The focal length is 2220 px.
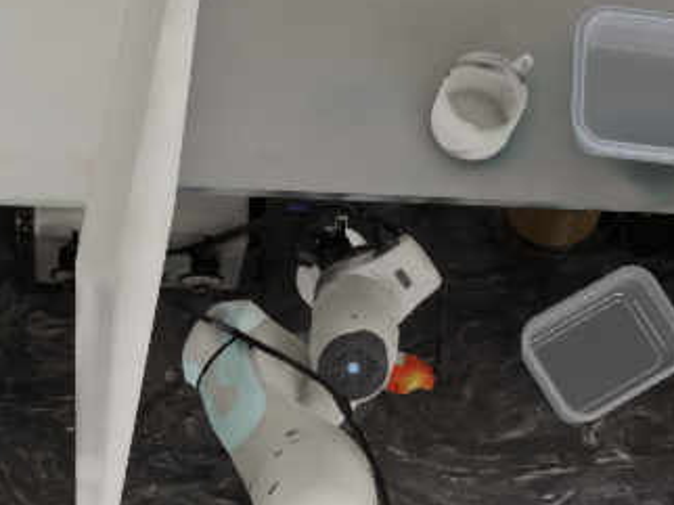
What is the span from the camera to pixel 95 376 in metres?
1.217

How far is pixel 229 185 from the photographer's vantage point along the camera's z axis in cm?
208.7

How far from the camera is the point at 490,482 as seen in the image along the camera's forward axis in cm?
251.4

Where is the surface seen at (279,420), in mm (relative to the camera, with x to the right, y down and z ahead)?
(-52, 151, 2007)

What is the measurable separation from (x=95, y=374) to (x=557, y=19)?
3.515ft

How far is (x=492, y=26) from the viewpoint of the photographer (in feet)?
7.125

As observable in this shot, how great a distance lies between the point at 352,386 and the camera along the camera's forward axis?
84.19 inches

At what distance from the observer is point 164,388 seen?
250.5cm

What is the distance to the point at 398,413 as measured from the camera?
2.527m

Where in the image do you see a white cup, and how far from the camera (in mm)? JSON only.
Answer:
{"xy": [474, 107], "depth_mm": 2133}

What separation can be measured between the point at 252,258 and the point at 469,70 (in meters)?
0.449

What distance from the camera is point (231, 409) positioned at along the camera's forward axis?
6.696ft

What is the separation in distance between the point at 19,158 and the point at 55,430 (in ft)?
1.928

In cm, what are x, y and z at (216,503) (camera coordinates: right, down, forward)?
(-13.4, 27.9, 247.0)
